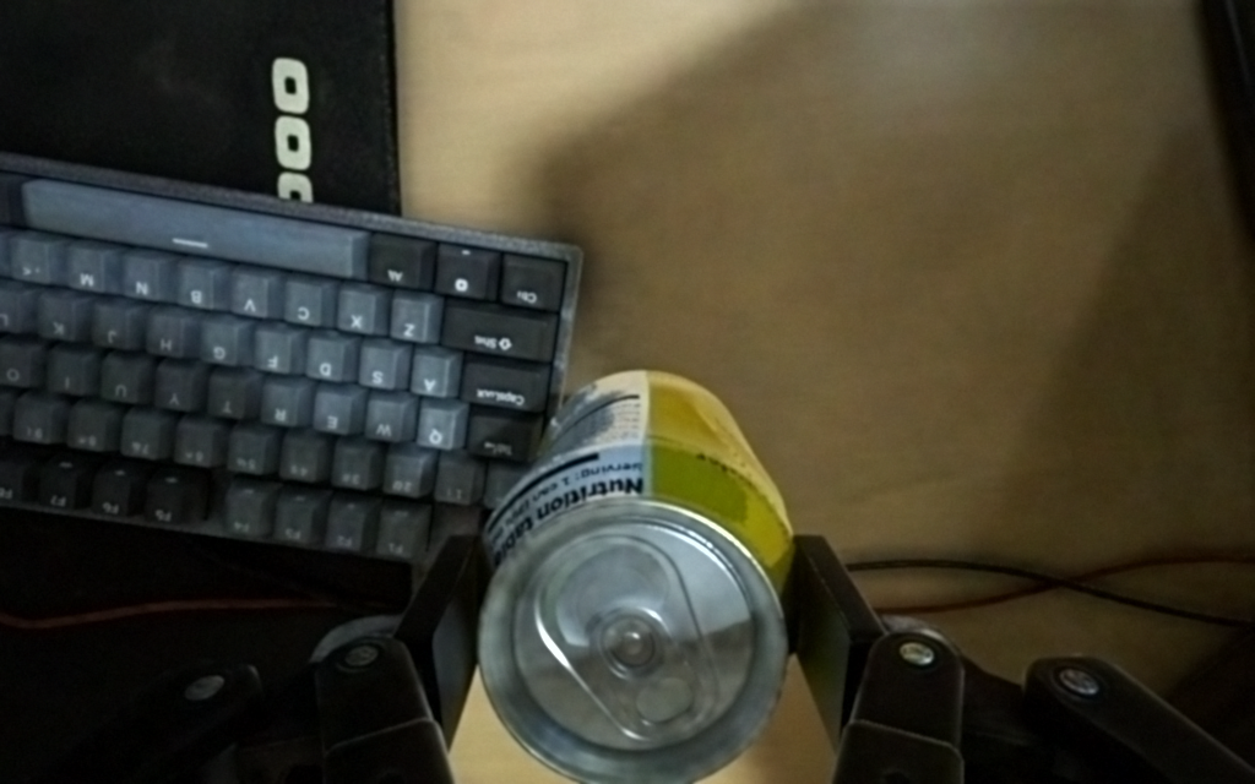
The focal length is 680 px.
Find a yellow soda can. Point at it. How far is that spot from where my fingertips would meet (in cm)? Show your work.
Where the fingertips would meet: at (636, 563), depth ≈ 14.5 cm
Yellow soda can: at (631, 592), depth ≈ 12.1 cm
Ahead = object depth - fingertip depth = 12.1 - 14.5 = -2.4 cm
Right of the fingertips ≈ -0.1 cm
Down from the fingertips ≈ -0.1 cm
Straight-line distance = √(ahead² + right² + down²) = √((-2.4)² + (-0.1)² + (-0.1)²) = 2.4 cm
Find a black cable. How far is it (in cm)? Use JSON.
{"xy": [862, 567], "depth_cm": 29.8}
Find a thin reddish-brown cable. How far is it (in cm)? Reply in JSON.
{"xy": [188, 604], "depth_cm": 28.9}
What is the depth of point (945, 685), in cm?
8.7
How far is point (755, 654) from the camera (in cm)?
12.3
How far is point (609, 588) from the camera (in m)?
0.122
